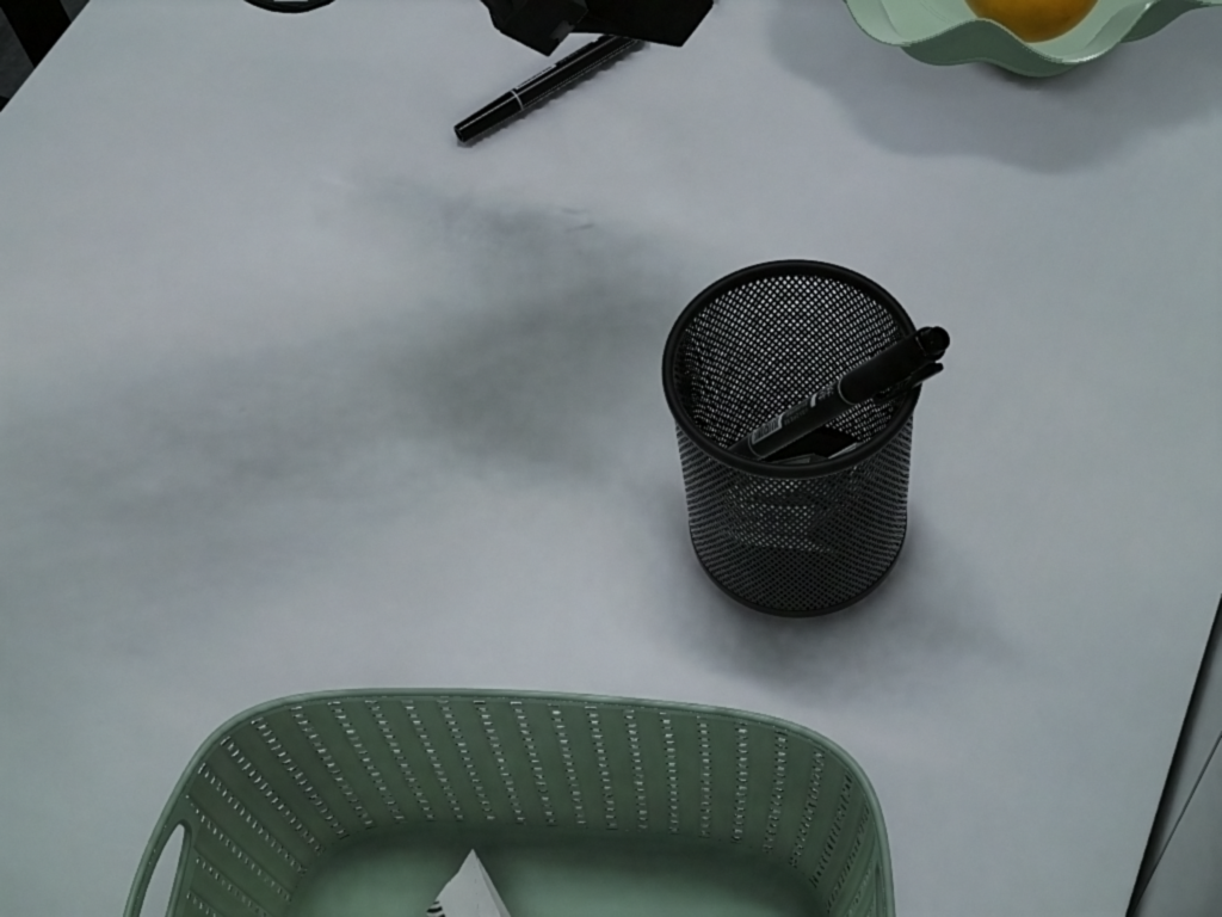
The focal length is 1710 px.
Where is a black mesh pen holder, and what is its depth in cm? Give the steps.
Location: (846, 577)
Opposite edges: (778, 260), (818, 616)
Size in pixels = √((818 − 778)² + (616 − 260)²) = 358 px
Actual size ≈ 12.8 cm
Depth = focal length × actual size ÷ size in pixels = 1710 × 12.8 ÷ 358 = 61.1 cm
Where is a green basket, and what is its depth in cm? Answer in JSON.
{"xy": [368, 859], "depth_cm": 57.7}
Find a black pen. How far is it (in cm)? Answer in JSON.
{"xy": [525, 98], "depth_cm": 74.7}
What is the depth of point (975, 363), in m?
0.658
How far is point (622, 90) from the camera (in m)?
0.754
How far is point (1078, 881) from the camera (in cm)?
54.9
